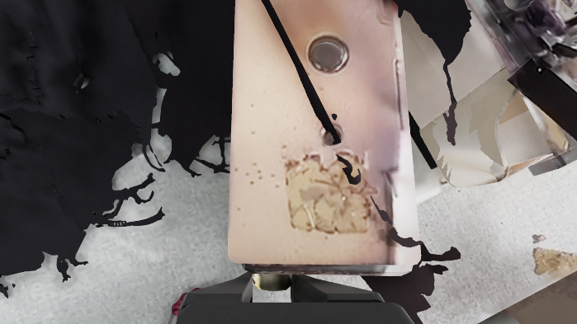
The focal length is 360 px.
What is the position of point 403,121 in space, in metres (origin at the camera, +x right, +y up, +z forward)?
(0.051, 0.018, 0.169)

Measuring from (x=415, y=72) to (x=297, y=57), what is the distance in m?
0.113

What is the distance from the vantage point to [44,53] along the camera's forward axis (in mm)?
218

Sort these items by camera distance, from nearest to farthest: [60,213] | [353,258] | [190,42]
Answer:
[353,258] < [60,213] < [190,42]

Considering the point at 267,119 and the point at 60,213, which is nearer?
the point at 267,119

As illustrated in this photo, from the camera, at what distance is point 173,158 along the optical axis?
10.29 inches

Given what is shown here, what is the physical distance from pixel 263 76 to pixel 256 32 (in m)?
0.023

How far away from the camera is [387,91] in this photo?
0.566 ft

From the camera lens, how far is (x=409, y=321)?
0.349 ft

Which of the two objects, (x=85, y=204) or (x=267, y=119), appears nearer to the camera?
(x=267, y=119)

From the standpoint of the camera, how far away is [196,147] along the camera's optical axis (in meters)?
0.264

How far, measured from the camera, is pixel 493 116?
206mm

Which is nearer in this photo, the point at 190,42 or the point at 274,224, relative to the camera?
the point at 274,224

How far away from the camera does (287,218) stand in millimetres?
153

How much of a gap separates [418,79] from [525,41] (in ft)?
0.236

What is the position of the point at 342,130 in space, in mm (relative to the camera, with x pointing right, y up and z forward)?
(23, 14, 165)

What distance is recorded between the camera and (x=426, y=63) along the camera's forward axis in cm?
23.5

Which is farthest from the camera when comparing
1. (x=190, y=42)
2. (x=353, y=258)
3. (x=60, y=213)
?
(x=190, y=42)

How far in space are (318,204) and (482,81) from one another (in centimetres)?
11.6

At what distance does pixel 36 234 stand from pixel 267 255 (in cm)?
18.1

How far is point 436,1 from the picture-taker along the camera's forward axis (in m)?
0.181

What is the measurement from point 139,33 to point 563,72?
0.264 meters

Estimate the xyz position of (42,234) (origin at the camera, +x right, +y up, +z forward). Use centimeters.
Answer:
(-16.8, -4.9, 22.9)
